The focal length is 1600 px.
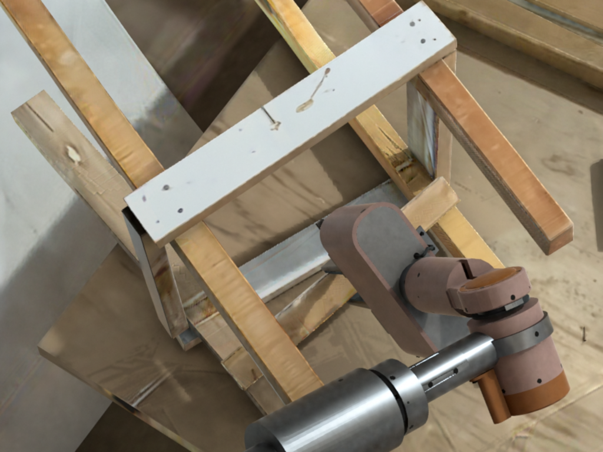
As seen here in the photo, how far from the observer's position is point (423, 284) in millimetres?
1196

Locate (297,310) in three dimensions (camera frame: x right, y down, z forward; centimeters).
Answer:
(-0.3, 7.4, 139.1)

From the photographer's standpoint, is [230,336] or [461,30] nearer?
[230,336]

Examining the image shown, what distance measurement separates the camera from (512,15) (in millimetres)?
1600

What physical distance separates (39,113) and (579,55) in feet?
1.746

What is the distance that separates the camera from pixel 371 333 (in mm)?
1478

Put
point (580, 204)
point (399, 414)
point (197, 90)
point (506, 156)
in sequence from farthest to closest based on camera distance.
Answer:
1. point (197, 90)
2. point (580, 204)
3. point (506, 156)
4. point (399, 414)

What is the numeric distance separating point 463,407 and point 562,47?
38.3 cm

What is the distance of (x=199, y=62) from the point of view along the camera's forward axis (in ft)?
8.133

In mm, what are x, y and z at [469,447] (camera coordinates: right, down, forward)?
(150, 198, 1425)

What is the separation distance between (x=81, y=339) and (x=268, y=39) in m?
1.096

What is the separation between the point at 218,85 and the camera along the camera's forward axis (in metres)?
2.459

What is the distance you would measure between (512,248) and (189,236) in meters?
0.399

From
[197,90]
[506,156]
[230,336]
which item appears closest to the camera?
[506,156]

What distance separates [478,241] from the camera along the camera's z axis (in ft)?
4.806

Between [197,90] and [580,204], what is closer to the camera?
[580,204]

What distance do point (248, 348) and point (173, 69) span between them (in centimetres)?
131.6

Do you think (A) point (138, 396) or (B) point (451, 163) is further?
(B) point (451, 163)

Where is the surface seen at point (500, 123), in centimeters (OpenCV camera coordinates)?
(19.7, -10.1, 157.8)

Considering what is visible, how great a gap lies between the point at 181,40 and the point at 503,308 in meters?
1.463

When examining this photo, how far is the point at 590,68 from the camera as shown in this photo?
1574 mm

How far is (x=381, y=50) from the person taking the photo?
4.136ft

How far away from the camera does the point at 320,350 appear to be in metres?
1.472
